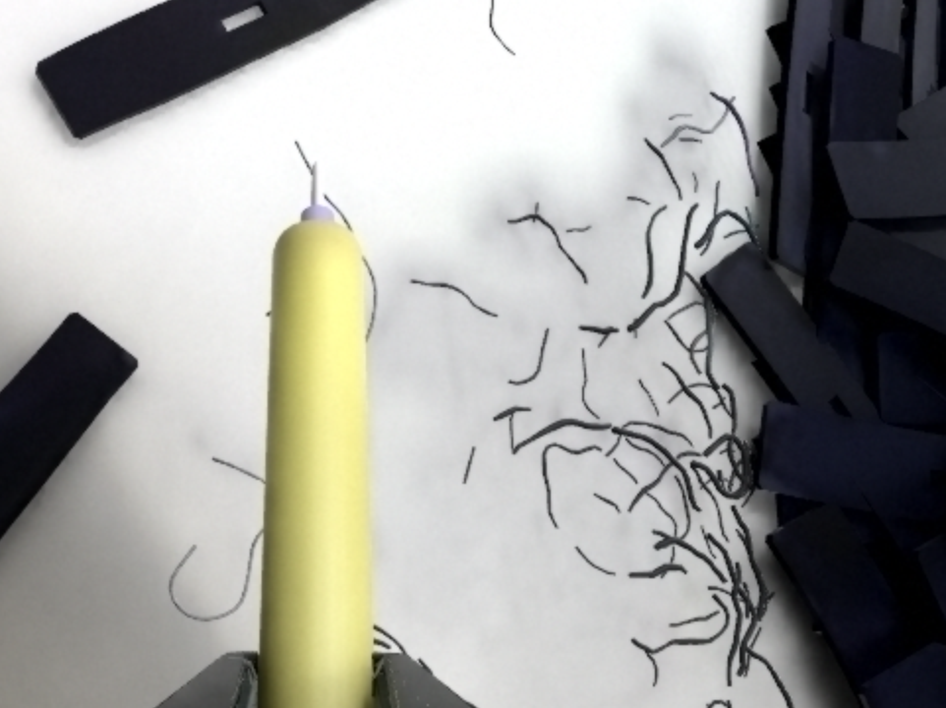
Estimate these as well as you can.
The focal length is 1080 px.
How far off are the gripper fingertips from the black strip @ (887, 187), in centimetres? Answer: 22.5
